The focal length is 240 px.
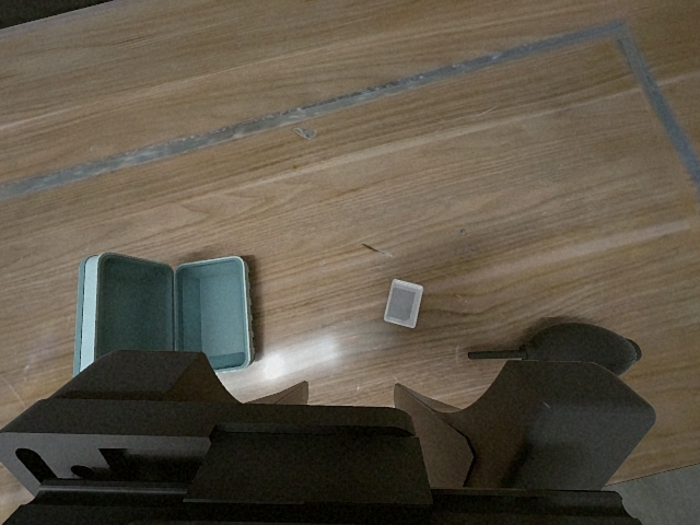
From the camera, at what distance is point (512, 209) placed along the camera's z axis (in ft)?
0.91

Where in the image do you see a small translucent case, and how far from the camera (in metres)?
[406, 304], 0.259 metres

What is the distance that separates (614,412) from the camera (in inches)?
1.54

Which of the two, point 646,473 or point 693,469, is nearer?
point 646,473

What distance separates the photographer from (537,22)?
31.7 cm

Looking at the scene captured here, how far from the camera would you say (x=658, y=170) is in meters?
0.27

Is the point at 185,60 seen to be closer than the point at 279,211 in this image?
No

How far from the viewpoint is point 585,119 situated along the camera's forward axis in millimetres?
290

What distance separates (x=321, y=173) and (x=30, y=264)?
36.9 centimetres

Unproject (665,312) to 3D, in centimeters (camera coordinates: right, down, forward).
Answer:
(32.9, 5.2, 24.8)

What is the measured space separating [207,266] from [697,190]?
1.819 ft

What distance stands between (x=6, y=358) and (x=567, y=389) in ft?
1.64

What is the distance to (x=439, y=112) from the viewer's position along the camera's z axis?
30.4 centimetres

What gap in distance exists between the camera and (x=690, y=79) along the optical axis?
290 millimetres

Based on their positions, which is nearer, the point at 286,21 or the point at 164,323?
the point at 164,323

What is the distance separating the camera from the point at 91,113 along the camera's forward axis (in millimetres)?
335

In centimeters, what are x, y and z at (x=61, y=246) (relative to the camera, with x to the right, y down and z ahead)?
(-35.1, -1.9, 30.4)

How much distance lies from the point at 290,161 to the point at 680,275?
0.45 metres
